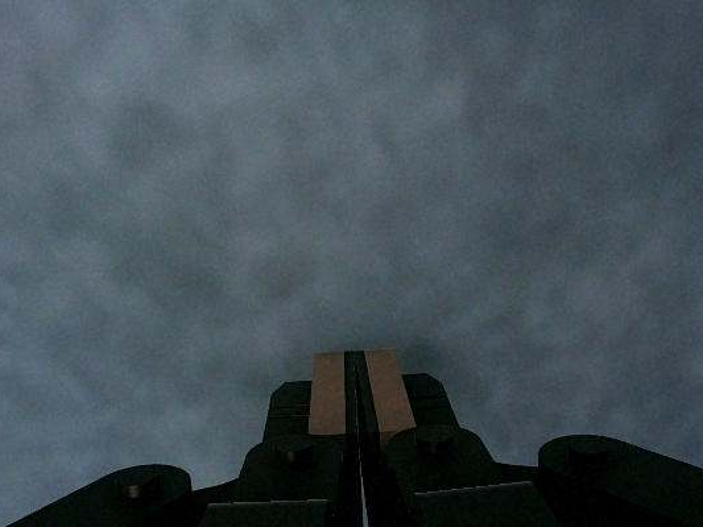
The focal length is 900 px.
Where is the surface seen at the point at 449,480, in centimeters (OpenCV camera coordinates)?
(1.1, 2.5, 10.3)

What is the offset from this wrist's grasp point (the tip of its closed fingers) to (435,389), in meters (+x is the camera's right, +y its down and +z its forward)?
(0.012, -0.006, -0.008)

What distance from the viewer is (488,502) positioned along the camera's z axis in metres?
0.09

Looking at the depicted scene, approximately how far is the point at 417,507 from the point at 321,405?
4.2 centimetres

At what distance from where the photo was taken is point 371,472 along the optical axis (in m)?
0.12

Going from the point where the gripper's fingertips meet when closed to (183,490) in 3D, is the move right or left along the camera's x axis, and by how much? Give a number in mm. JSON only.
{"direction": "left", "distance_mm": 20}

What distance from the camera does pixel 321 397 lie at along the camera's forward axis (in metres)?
0.13

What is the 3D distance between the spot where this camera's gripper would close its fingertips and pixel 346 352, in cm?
1.1

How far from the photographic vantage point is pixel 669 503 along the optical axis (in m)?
0.10

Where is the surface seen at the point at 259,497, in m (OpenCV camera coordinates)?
(-0.010, 0.026, 0.102)

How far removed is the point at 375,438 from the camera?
4.71 inches

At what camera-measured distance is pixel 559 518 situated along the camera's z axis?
10.3 centimetres

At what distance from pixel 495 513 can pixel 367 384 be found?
53mm

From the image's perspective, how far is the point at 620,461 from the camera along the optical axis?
0.344ft

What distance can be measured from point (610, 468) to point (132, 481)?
0.06 metres

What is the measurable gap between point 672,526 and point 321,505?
0.04 meters

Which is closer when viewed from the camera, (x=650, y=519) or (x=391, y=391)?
(x=650, y=519)

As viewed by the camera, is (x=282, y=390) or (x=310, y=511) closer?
(x=310, y=511)

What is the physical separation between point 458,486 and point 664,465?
0.079 feet

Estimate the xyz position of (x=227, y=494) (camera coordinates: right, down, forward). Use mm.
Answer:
(-16, 29, 113)

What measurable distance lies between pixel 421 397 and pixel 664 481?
4.8cm

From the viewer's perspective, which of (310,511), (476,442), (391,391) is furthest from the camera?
(391,391)

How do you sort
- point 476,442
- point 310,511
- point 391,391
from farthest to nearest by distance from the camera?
point 391,391 > point 476,442 > point 310,511

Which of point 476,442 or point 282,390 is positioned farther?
point 282,390

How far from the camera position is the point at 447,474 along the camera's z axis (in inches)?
4.10

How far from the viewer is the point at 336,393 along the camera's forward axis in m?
0.13
